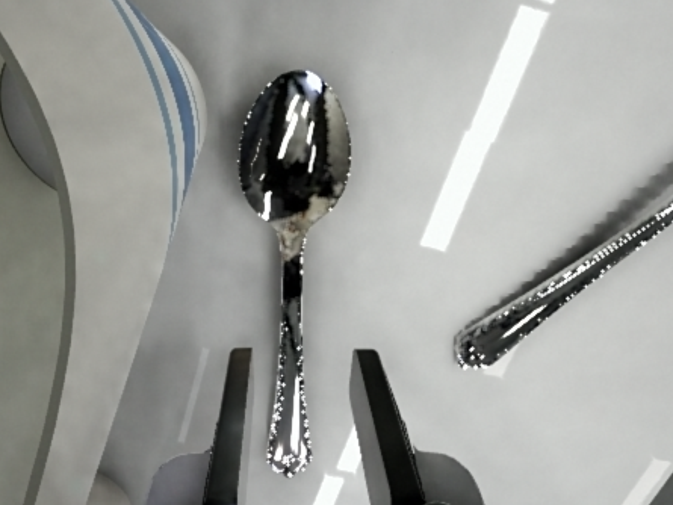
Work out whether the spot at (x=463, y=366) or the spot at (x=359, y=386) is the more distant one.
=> the spot at (x=463, y=366)
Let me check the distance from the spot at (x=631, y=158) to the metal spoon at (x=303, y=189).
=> Just about 0.117 metres.
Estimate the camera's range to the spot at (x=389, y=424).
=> About 0.093 metres.
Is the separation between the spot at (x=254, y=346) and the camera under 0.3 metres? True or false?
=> true
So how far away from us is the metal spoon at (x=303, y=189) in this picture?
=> Close to 0.119 metres.
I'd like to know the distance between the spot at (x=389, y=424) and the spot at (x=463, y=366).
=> About 0.082 metres, straight-line.
